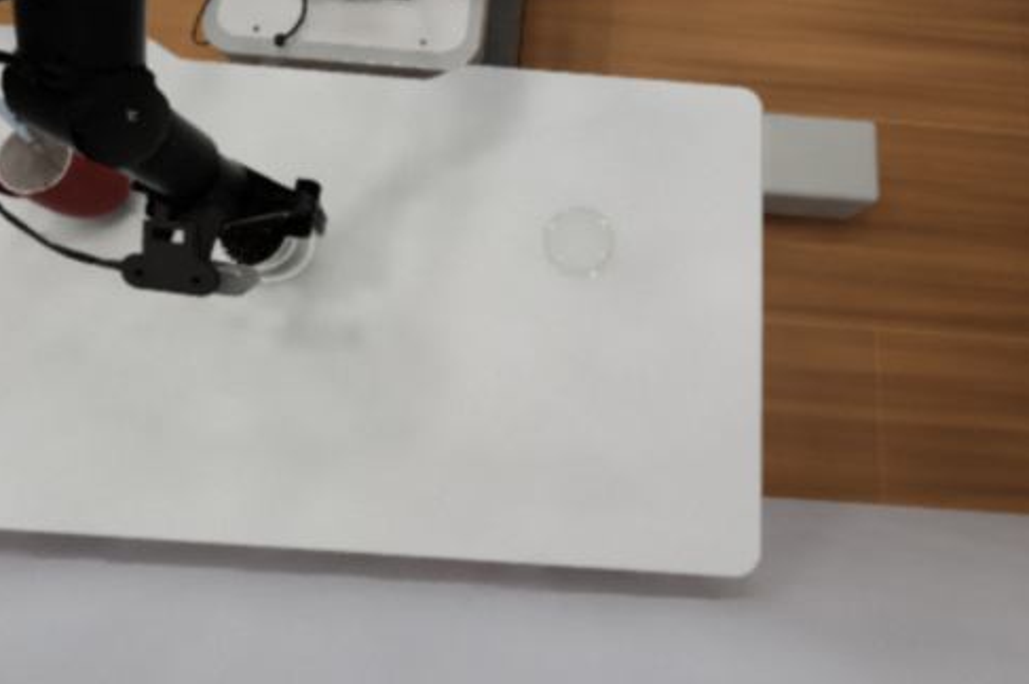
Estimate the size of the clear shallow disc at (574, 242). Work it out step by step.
Actual size ≈ 8.9 cm
Edges: (543, 242), (616, 242)
Size in the image = 616 − 543 = 73 px
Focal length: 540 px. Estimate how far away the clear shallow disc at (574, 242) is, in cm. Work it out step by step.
Distance from the camera = focal length × actual size ÷ size in the image = 540 × 8.9 ÷ 73 = 65.8 cm
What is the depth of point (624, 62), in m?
1.55
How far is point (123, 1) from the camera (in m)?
0.29
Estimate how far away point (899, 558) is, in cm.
87.5
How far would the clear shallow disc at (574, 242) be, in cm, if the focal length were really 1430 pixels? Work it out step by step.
Distance from the camera = focal length × actual size ÷ size in the image = 1430 × 8.9 ÷ 73 = 174.3 cm
